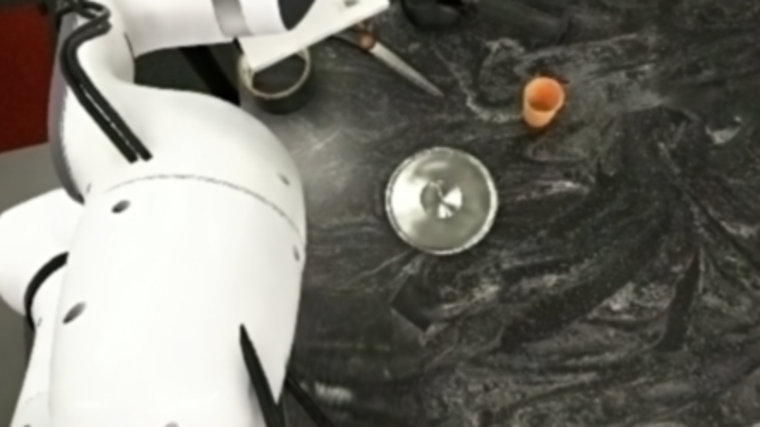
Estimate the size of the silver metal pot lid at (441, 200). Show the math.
Actual size ≈ 12.2 cm
Opposite edges: (386, 200), (497, 200)
Size in pixels = 497 − 386 = 111 px
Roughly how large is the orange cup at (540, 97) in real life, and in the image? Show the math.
Actual size ≈ 5.3 cm
Opposite edges: (525, 119), (554, 80)
Size in pixels = √((554 − 525)² + (119 − 80)²) = 49 px
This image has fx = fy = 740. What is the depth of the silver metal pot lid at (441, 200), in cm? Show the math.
Distance from the camera = focal length × actual size / size in pixels = 740 × 12.2 / 111 = 81.3 cm
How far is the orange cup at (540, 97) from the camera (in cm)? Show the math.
Distance from the camera = focal length × actual size / size in pixels = 740 × 5.3 / 49 = 80.0 cm
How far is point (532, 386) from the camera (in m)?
0.760
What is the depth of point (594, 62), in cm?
84.7
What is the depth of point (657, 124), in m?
0.817
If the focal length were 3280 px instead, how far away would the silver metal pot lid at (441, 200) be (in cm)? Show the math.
Distance from the camera = focal length × actual size / size in pixels = 3280 × 12.2 / 111 = 360.5 cm
